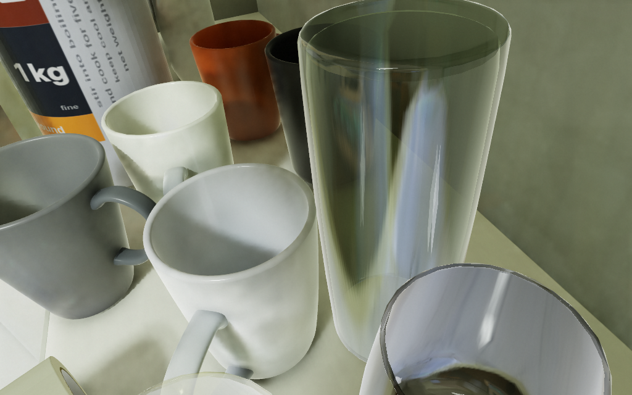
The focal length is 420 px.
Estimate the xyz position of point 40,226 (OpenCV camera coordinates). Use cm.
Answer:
(-13.9, 1.5, 21.3)

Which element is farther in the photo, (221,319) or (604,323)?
(604,323)

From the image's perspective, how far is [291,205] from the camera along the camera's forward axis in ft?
0.750

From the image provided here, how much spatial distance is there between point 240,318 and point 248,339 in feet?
0.062

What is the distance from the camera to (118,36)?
12.82 inches

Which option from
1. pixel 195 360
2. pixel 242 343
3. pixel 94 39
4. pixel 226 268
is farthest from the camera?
pixel 94 39

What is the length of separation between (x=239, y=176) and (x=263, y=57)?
0.190 meters

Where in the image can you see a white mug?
[240, 265]

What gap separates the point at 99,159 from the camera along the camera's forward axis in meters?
0.243

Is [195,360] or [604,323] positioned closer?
[195,360]

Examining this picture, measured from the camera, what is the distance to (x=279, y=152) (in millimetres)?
413

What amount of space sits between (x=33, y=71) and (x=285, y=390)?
29.4cm

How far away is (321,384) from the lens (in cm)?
23.3

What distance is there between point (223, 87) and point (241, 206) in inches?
7.34

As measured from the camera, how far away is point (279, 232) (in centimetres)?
24.9

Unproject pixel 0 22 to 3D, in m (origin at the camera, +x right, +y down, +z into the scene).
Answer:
(-0.221, -0.123, 0.296)

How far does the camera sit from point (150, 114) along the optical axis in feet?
1.050

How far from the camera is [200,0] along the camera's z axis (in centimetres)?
49.9
